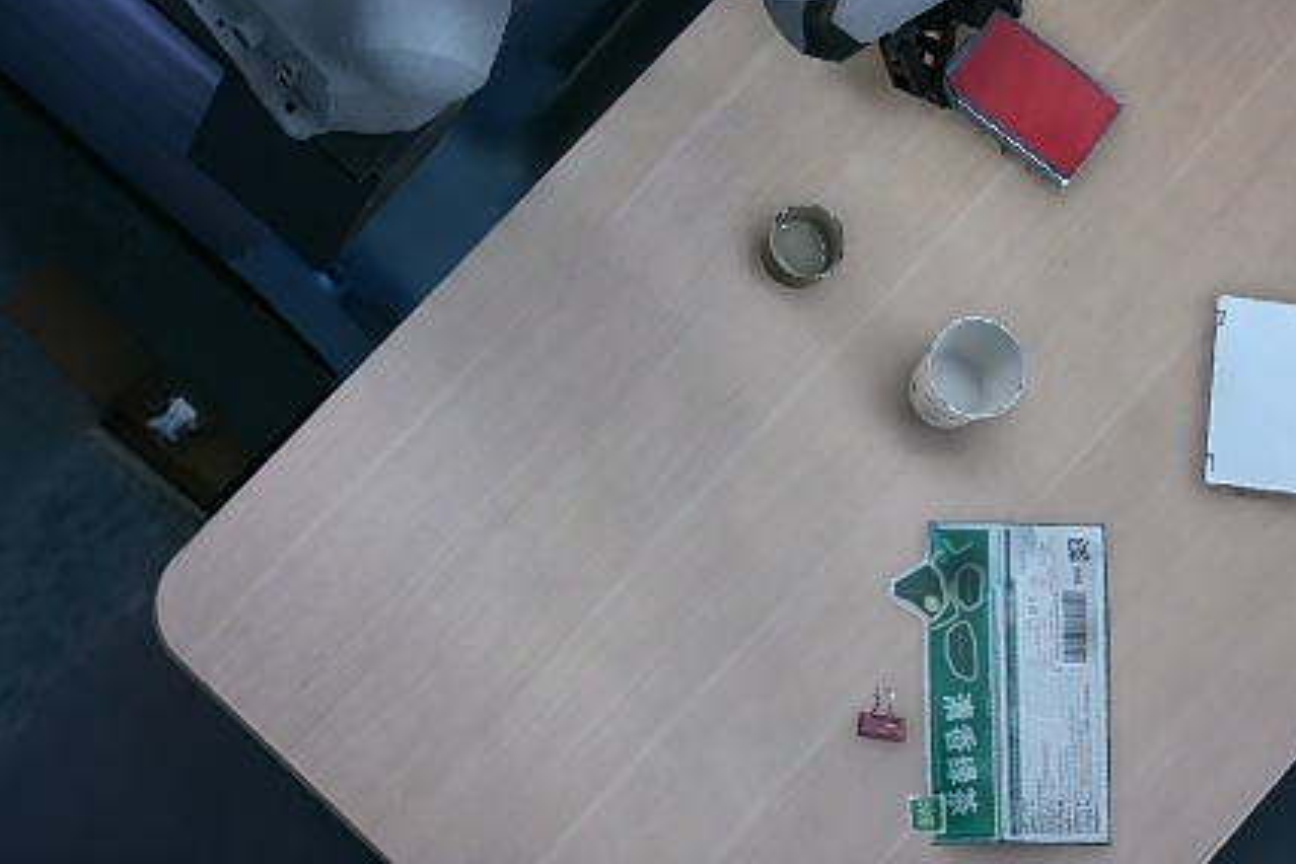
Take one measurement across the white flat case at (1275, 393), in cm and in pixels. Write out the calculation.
Real size: about 14.2 cm
Endpoints: (1268, 492), (1282, 304)
Apparent size = sqrt((1282 - 1268)^2 + (492 - 304)^2) = 189 px
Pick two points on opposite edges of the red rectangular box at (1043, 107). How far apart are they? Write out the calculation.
Real size: about 12.4 cm
Endpoints: (961, 45), (1094, 146)
Apparent size = sqrt((1094 - 961)^2 + (146 - 45)^2) = 167 px
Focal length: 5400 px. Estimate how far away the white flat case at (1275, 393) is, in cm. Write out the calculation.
Distance from the camera = focal length * real size / apparent size = 5400 * 14.2 / 189 = 405.7 cm
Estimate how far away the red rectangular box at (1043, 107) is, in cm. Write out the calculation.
Distance from the camera = focal length * real size / apparent size = 5400 * 12.4 / 167 = 401.0 cm
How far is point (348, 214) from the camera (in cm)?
402.2
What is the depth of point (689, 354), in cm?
391.8
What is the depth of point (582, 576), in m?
3.866
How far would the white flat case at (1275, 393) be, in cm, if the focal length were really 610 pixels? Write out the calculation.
Distance from the camera = focal length * real size / apparent size = 610 * 14.2 / 189 = 45.8 cm
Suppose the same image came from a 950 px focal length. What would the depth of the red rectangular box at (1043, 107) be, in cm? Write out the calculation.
Distance from the camera = focal length * real size / apparent size = 950 * 12.4 / 167 = 70.5 cm
